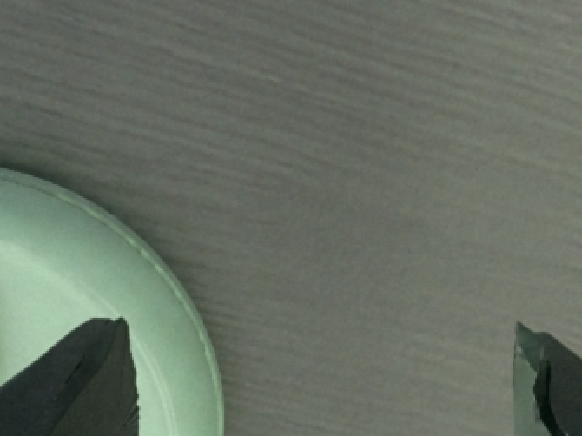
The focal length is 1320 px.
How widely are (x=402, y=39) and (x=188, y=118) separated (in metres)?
0.047

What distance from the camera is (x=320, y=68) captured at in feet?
0.885

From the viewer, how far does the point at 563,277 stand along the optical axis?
0.279m

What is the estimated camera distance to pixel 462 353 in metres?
0.286

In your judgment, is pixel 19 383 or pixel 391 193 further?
pixel 391 193

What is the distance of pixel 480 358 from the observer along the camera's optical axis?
286mm

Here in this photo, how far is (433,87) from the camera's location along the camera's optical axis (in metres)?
0.269

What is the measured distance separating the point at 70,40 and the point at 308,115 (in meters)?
0.051

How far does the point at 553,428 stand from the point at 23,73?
0.567 feet

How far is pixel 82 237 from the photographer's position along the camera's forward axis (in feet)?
0.881

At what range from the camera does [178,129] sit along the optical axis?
0.905 ft

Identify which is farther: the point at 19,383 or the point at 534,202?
the point at 534,202

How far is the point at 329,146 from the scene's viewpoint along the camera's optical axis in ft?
0.901

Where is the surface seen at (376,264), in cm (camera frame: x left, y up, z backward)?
(-1.8, -1.0, -28.1)

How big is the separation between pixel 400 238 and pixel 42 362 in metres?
0.160

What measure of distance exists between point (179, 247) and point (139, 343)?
0.085 ft

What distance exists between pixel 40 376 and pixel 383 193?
161 millimetres

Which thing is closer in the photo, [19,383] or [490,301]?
[19,383]

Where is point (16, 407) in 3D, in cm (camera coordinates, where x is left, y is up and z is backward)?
(2.4, -1.6, -11.5)

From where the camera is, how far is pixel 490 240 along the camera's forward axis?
0.911 ft

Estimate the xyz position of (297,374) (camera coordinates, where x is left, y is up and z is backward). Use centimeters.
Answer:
(-0.2, -3.4, -29.0)
